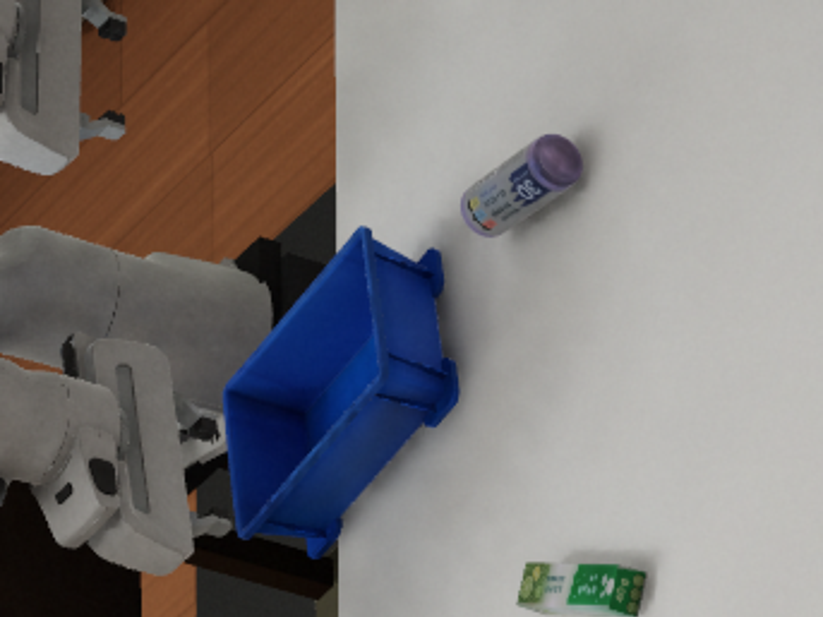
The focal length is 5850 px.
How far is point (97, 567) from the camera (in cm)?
502.7
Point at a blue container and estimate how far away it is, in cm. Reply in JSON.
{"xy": [375, 392], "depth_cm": 468.0}
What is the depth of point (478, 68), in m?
4.828
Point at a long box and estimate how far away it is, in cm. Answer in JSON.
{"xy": [567, 589], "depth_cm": 442.4}
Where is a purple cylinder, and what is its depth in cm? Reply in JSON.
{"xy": [548, 154], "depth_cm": 461.8}
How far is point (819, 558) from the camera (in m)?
4.185
